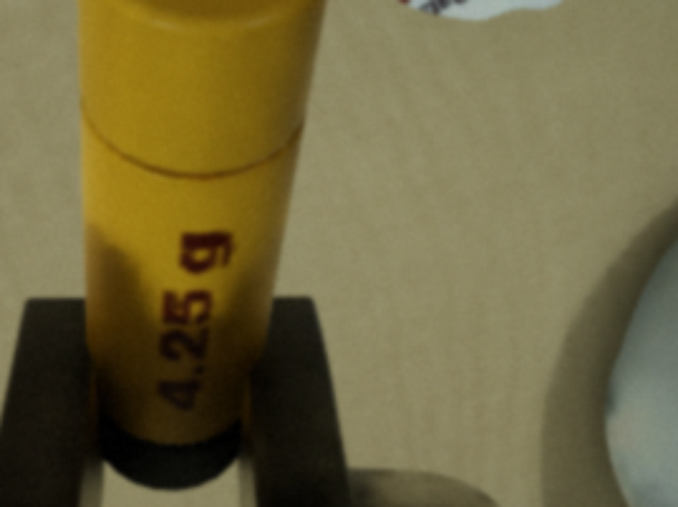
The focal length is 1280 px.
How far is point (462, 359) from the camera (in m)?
0.40
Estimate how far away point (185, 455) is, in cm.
11.6
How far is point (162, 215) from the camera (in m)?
0.09
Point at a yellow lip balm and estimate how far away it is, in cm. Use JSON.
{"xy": [197, 235], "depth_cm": 8.9}
